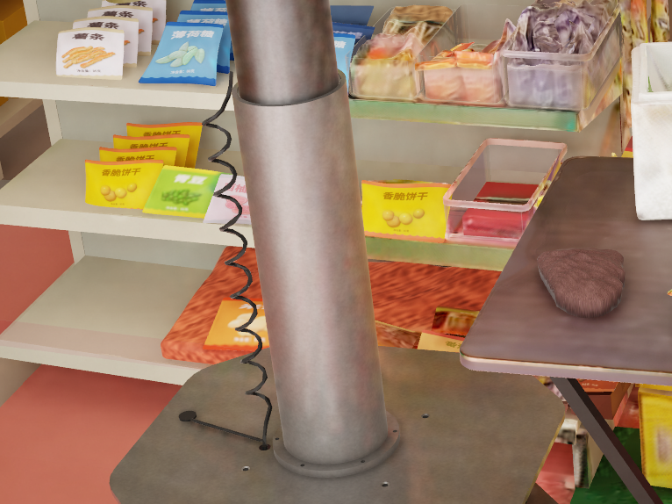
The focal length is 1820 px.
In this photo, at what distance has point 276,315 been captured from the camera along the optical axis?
8.402 ft

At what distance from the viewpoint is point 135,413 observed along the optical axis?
3593 mm

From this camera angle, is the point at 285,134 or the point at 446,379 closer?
the point at 285,134

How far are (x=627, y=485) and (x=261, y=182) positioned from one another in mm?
635

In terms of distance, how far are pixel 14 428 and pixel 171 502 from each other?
1.049 m

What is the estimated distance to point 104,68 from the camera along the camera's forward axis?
3.307 metres

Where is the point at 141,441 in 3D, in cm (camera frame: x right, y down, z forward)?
(-29.8, 29.0, 278.2)

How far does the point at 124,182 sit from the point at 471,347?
1.367m

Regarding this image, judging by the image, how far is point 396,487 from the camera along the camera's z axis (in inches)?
101.91

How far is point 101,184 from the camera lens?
343.8cm

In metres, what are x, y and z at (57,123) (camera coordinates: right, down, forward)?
(-0.580, -0.268, 3.779)

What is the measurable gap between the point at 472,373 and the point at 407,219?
1.350 ft

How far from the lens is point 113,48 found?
330.4 centimetres

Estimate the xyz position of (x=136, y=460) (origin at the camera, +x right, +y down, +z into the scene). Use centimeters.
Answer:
(-30.1, 31.4, 273.4)

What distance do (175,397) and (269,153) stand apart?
1.995 ft

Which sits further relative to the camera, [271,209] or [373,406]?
[373,406]

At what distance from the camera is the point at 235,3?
2368mm

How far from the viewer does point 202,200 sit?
3341mm

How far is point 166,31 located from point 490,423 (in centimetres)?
101.2

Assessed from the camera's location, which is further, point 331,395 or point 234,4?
point 331,395

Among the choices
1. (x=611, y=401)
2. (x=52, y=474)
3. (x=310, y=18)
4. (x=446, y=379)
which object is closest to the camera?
(x=310, y=18)

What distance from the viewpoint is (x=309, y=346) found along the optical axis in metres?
2.557

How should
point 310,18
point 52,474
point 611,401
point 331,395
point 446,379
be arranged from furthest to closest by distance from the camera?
point 52,474
point 611,401
point 446,379
point 331,395
point 310,18
